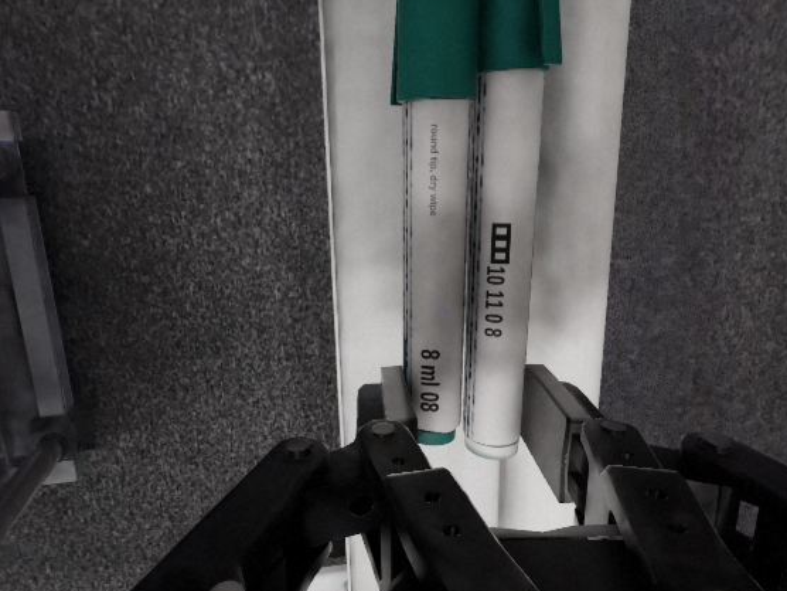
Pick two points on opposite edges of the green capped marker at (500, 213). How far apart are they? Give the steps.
Physical size ≈ 10.5 cm
Opposite edges: (484, 457), (510, 69)
Size in the image = √((510 - 484)² + (457 - 69)²) = 389 px
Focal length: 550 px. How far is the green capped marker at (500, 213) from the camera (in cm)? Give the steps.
Depth = focal length · physical size / size in the image = 550 · 10.5 / 389 = 14.8 cm
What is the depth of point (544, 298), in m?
0.188
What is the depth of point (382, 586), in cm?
10.3
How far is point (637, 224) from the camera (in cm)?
105.5
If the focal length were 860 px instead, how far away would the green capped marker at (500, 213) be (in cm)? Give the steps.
Depth = focal length · physical size / size in the image = 860 · 10.5 / 389 = 23.2 cm
